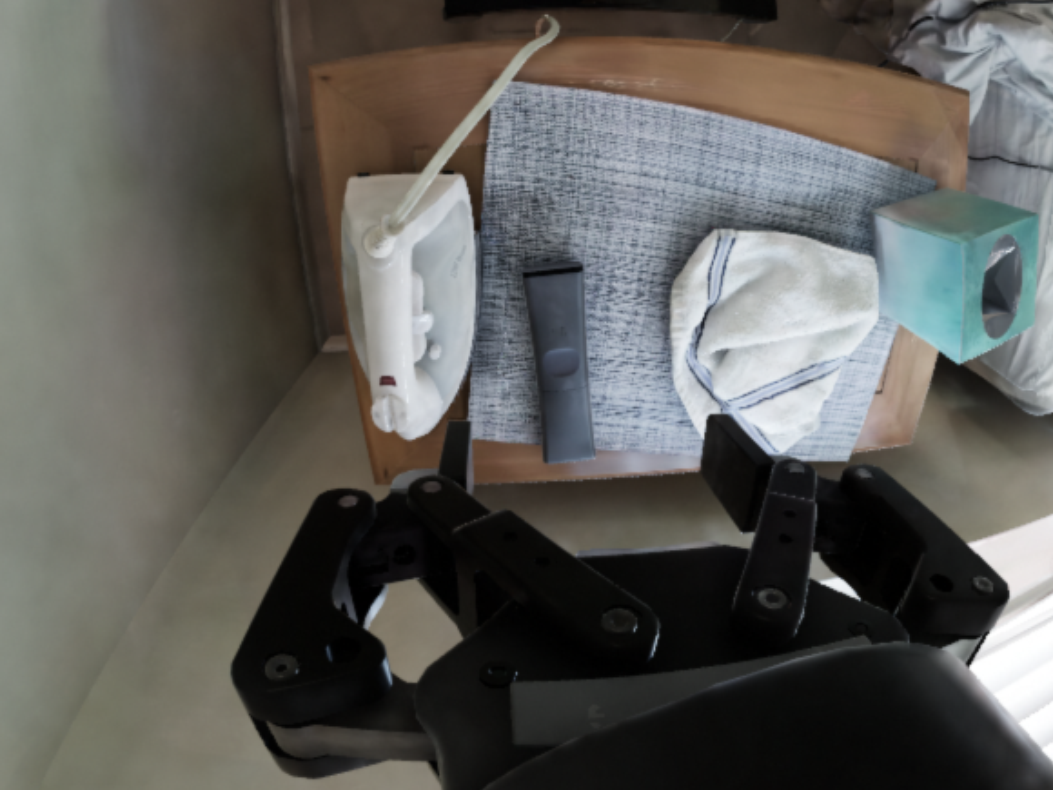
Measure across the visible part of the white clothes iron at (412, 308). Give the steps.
True span ~ 21.0 cm
Endpoints: (412, 174), (412, 439)
Apparent span = 439 - 174 = 265 px
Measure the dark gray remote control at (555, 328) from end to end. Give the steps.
True span ~ 11.2 cm
Endpoints: (552, 263), (558, 390)
Apparent span = sqrt((558 - 552)**2 + (390 - 263)**2) = 127 px
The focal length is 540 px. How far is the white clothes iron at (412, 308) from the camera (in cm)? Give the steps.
Distance from the camera = focal length * true span / apparent span = 540 * 21.0 / 265 = 42.8 cm
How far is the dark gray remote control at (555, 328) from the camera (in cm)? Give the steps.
Distance from the camera = focal length * true span / apparent span = 540 * 11.2 / 127 = 47.6 cm
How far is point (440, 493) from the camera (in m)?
0.11
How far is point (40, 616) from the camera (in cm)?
32.8
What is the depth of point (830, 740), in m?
0.03
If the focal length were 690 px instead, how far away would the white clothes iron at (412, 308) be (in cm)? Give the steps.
Distance from the camera = focal length * true span / apparent span = 690 * 21.0 / 265 = 54.7 cm
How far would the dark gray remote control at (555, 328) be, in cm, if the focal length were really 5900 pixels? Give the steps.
Distance from the camera = focal length * true span / apparent span = 5900 * 11.2 / 127 = 520.3 cm
